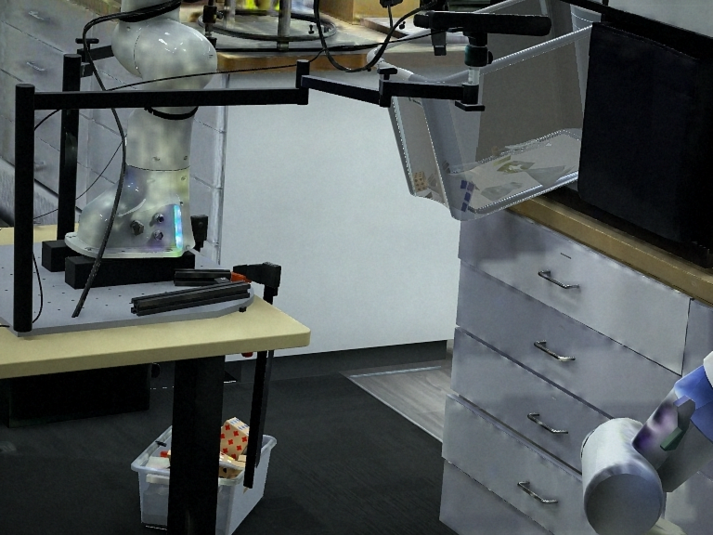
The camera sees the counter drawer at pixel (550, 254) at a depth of 423 centimetres.
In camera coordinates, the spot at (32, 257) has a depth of 353 centimetres.
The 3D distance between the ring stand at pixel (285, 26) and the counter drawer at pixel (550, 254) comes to 154 centimetres.
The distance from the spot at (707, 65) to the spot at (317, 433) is 196 centimetres.
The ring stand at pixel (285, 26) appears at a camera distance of 556 centimetres.
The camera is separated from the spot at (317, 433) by 548 centimetres.
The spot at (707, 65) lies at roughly 379 centimetres from the camera.
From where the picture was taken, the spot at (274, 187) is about 567 centimetres away.
